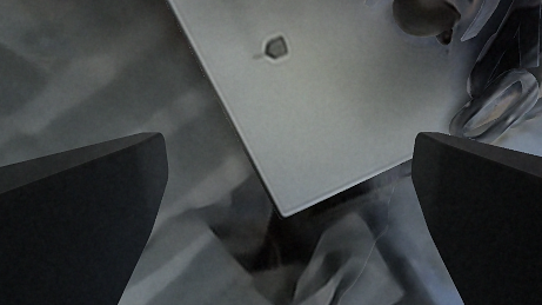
Q: how far are the fingertips from the spot at pixel (19, 18)? Tell me briefly.
Something like 20.4 cm.
How far is the fingertip position from the spot at pixel (140, 44)? Tell me briefly.
Distance is 24.9 cm.
